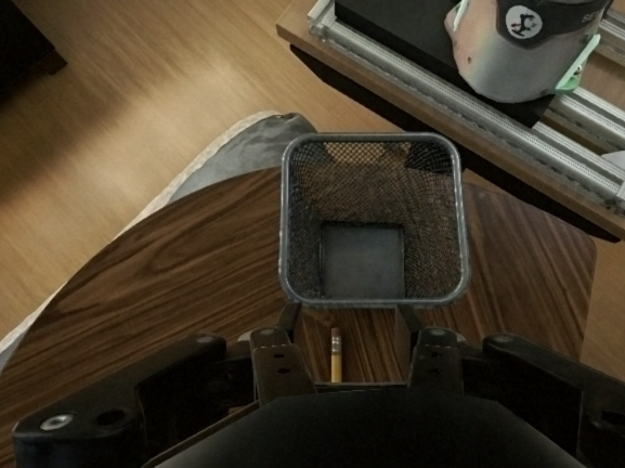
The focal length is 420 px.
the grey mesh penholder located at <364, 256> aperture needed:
0.10 metres
